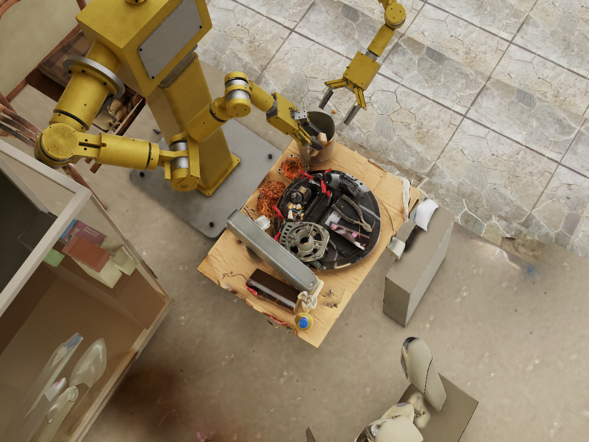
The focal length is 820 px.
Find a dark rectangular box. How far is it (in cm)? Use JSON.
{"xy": [269, 284], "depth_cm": 251.9}
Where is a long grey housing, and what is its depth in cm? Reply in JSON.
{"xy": [256, 236], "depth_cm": 247.0}
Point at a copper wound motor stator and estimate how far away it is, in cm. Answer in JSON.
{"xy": [291, 178], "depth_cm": 264.5}
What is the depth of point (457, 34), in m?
3.472
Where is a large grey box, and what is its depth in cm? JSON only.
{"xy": [416, 253], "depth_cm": 261.2}
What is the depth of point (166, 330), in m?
2.978
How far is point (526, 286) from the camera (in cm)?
298.8
